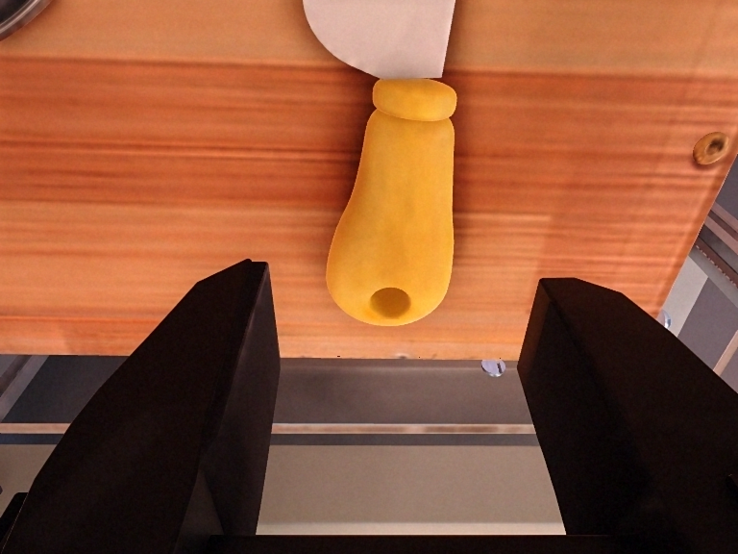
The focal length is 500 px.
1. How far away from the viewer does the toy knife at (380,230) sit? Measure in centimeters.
Seen from the camera, the toy knife at (380,230) lies at a depth of 9.8 centimeters.
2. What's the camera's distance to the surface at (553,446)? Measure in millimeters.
From where the picture was taken, the surface at (553,446) is about 71 millimeters away.
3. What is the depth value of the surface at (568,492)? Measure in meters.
The z-distance from the camera to the surface at (568,492) is 0.066 meters.
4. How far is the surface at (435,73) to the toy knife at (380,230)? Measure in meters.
As the crow flies, the surface at (435,73) to the toy knife at (380,230) is 0.030 meters.
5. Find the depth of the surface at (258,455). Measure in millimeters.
Measured from the camera, the surface at (258,455) is 70 millimeters away.
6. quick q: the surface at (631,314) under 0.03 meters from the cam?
No.
